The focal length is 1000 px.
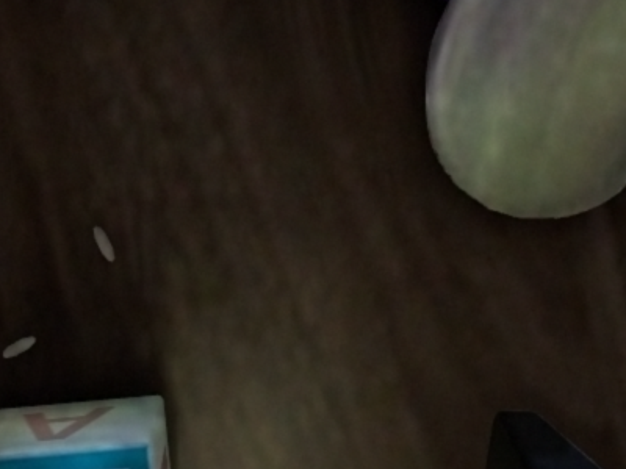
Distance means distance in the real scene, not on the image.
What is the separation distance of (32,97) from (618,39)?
9.1cm

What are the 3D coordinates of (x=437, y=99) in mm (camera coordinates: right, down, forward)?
(18, -20, 147)

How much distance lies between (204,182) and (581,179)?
0.194 ft

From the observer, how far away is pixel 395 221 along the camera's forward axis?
0.554ft

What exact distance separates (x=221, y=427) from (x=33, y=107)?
62 millimetres

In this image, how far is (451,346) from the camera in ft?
0.562

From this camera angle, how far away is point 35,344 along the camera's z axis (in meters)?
0.165

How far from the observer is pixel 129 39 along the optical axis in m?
0.163

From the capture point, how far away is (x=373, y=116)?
167 millimetres

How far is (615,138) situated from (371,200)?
0.039 m

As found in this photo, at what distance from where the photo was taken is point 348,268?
0.554 feet

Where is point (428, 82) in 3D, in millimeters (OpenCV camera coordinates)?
(16, -22, 146)

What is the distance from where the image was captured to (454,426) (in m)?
0.172

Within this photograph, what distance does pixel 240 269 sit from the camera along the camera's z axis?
16.7 cm

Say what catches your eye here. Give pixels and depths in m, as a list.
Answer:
- wooden spoon (550, 82): 0.152 m
